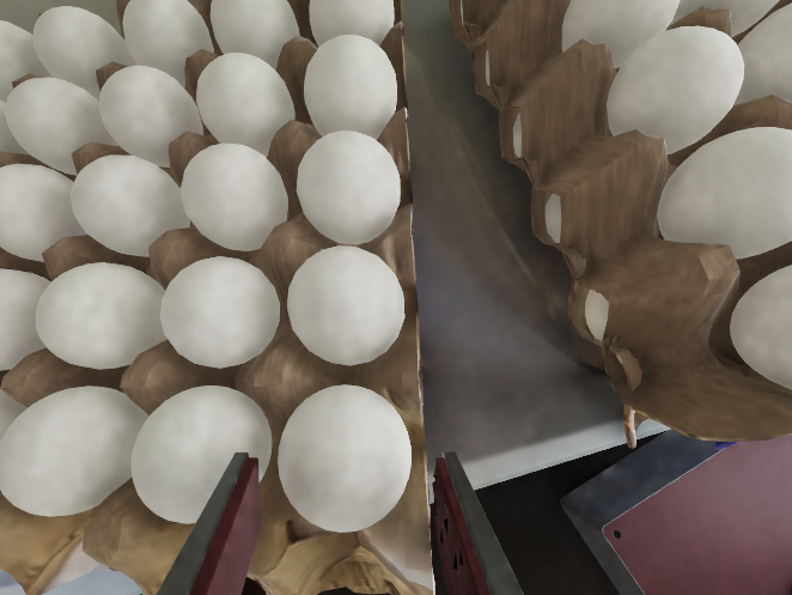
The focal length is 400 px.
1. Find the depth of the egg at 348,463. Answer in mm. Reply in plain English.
In this image, the depth of the egg at 348,463 is roughly 109 millimetres.
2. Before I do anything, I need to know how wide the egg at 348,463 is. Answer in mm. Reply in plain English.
The physical width of the egg at 348,463 comes out to 40 millimetres.
